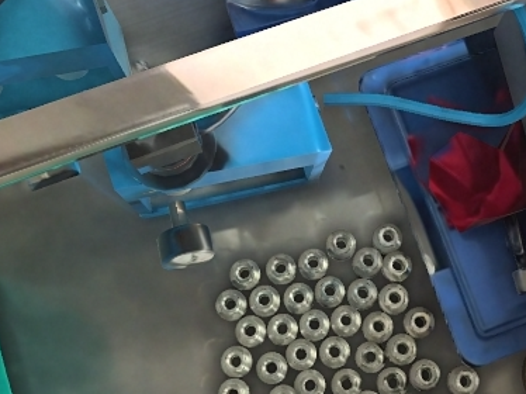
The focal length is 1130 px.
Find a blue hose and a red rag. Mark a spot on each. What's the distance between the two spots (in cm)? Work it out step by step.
Blue hose: pixel (433, 111), depth ≈ 95.5 cm
Red rag: pixel (467, 190), depth ≈ 101.8 cm
Gap in the image plane ≈ 8.1 cm
Depth gap = 101.8 − 95.5 = 6.3 cm
Distance = √(gap in the image plane² + depth gap²) = √(8.1² + 6.3²) = 10.3 cm
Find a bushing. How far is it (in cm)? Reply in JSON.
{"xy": [397, 356], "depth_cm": 106.1}
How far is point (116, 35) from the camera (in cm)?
106.1
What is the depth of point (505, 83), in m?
1.090
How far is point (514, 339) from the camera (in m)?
1.028
